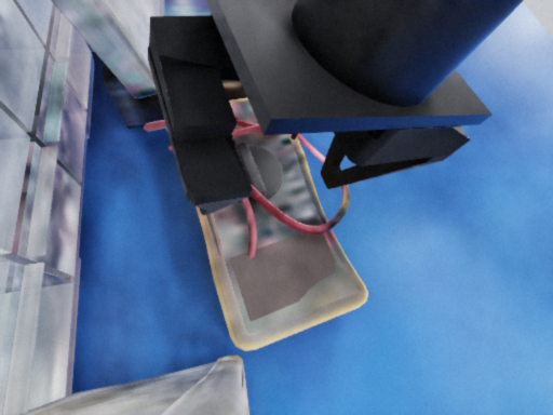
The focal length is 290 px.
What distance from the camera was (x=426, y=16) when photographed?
68 millimetres

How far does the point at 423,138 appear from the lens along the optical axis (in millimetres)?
121

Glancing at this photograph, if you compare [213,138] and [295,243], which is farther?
[295,243]

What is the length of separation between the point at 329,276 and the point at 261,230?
0.161 ft

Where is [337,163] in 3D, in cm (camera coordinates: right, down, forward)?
(4.2, -3.0, 19.5)

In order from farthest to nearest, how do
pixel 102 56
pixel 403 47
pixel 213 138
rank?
pixel 102 56, pixel 213 138, pixel 403 47

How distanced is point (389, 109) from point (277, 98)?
39 millimetres

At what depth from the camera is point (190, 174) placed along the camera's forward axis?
8.7 cm

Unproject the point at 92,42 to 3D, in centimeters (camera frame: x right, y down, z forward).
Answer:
(-9.7, -8.7, 15.1)

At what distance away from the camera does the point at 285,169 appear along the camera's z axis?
196mm

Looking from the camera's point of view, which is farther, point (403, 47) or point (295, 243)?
point (295, 243)

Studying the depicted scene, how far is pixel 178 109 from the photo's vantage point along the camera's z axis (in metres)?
0.088

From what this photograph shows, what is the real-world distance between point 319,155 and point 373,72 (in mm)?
153

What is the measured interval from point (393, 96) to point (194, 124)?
0.061 m

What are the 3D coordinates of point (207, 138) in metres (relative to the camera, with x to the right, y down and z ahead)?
(-0.023, -0.023, 0.095)

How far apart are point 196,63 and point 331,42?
4.7cm

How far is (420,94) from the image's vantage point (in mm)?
90

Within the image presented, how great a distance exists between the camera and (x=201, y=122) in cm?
8.9

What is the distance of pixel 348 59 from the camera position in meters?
0.081

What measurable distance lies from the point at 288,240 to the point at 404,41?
123 millimetres

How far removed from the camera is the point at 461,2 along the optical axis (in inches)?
2.56

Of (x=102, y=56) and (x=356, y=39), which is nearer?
(x=356, y=39)

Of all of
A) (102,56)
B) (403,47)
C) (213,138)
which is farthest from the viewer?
(102,56)
